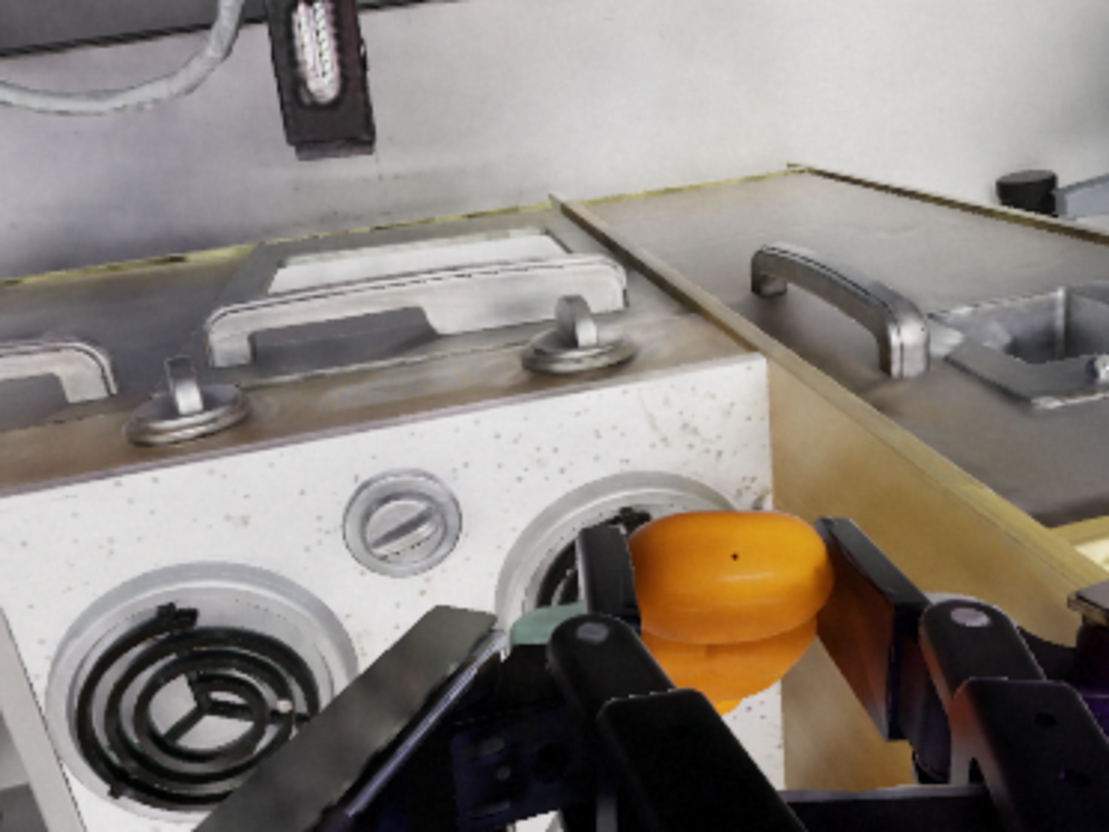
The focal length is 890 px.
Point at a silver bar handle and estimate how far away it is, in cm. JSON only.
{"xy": [409, 314], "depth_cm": 60.7}
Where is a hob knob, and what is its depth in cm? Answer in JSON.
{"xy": [395, 517], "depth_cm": 39.3}
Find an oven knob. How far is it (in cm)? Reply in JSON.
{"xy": [213, 404], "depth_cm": 41.6}
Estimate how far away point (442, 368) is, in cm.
47.1
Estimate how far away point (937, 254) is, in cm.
57.8
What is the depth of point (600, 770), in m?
0.098
